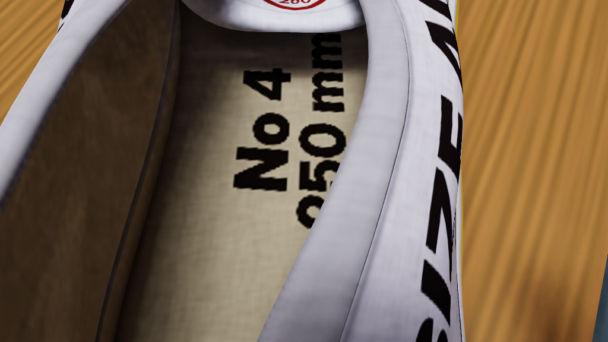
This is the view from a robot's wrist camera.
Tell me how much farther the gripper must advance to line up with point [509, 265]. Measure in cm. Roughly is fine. 4
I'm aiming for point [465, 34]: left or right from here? right
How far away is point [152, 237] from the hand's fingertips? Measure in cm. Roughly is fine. 4
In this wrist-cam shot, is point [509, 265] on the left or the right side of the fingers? right
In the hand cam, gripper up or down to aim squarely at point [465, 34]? up
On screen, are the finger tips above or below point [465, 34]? below
